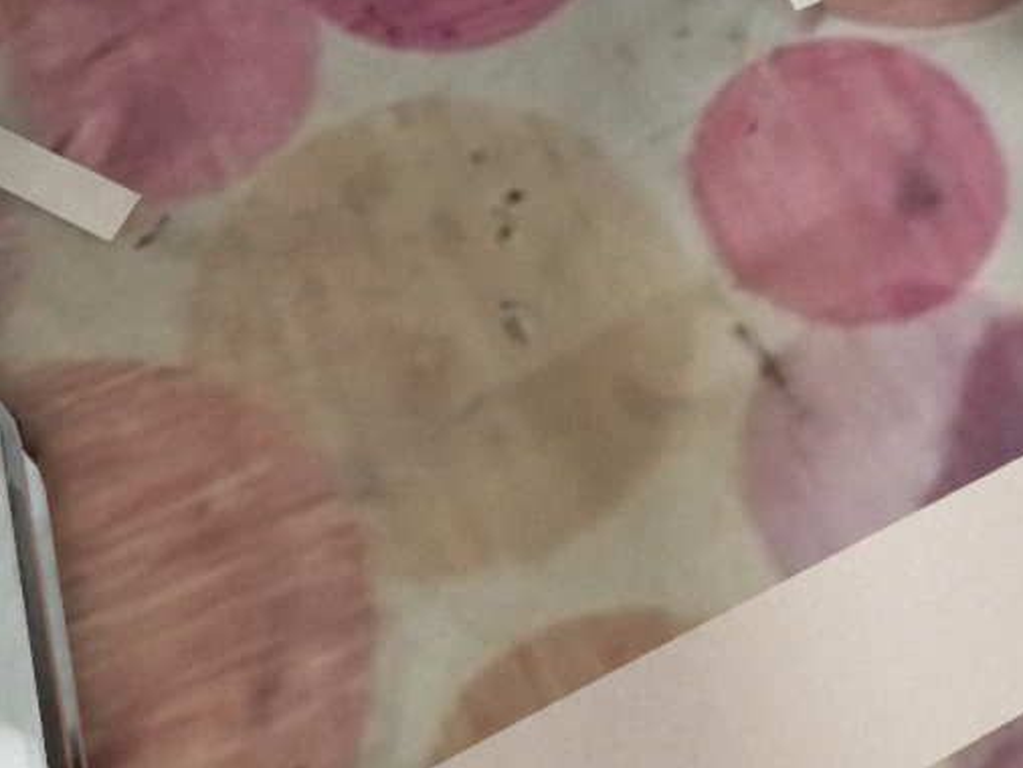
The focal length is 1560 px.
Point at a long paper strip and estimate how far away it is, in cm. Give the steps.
Position in the image: (769, 716)
Edges: (903, 518), (1010, 720)
Span in the image = √((1010 − 903)² + (720 − 518)²) = 229 px
Real span ≈ 2.7 cm
Depth = focal length × real span / span in the image = 1560 × 2.7 / 229 = 18.4 cm
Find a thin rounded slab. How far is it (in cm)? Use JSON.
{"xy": [9, 437], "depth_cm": 18.9}
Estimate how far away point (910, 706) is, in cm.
18.9
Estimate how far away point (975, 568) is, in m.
0.195
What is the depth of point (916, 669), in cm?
19.0
